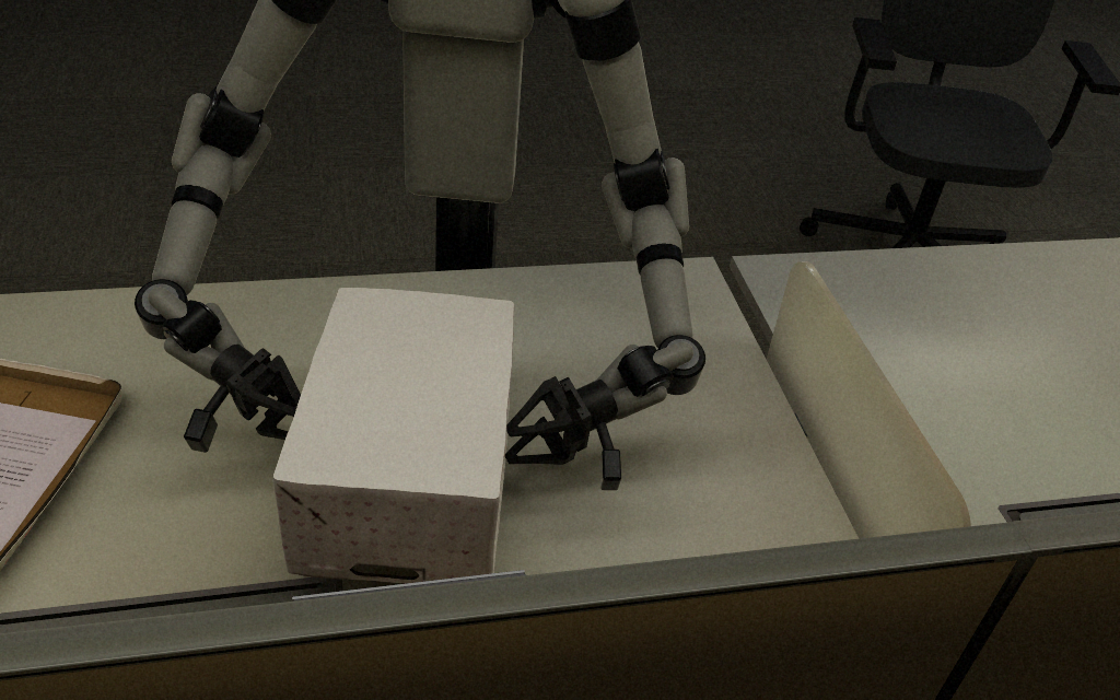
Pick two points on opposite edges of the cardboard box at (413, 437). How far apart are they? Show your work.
Physical span ≈ 24.8 cm
Edges: (289, 428), (507, 444)
Apparent span = √((507 - 289)² + (444 - 428)²) = 219 px
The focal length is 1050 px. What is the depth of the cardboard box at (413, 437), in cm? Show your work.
Distance = focal length × physical span / apparent span = 1050 × 24.8 / 219 = 118.9 cm
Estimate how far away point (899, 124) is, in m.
2.876
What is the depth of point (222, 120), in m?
1.405
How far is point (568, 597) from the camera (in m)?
0.976
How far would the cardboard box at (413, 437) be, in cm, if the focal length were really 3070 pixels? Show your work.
Distance = focal length × physical span / apparent span = 3070 × 24.8 / 219 = 347.7 cm
